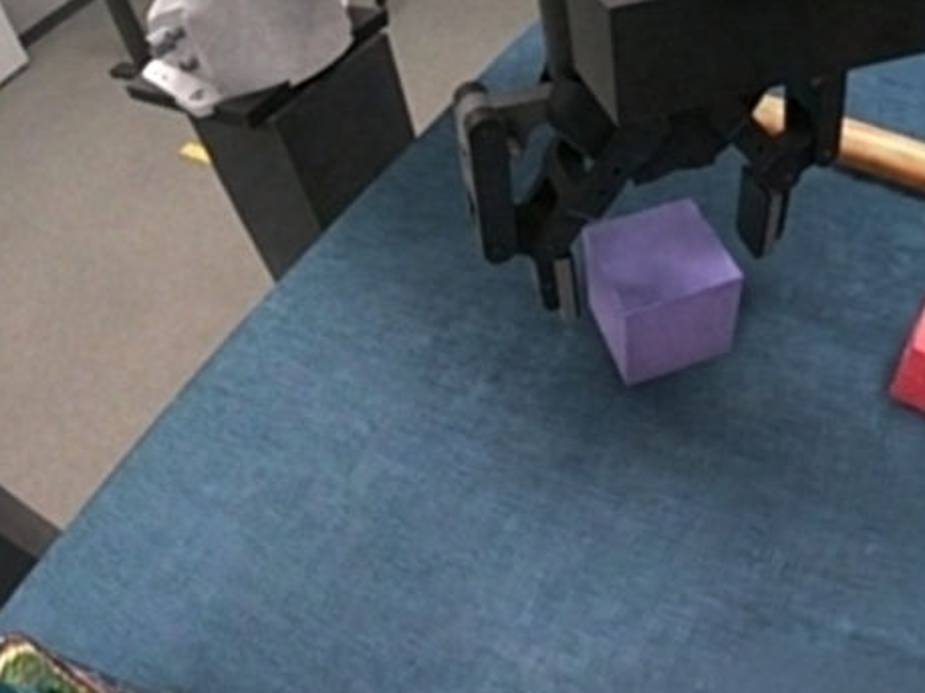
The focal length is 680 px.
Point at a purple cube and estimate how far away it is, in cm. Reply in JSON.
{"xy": [653, 325], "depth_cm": 25.8}
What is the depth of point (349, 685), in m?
0.21
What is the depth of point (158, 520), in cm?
26.6
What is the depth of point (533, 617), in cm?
22.0
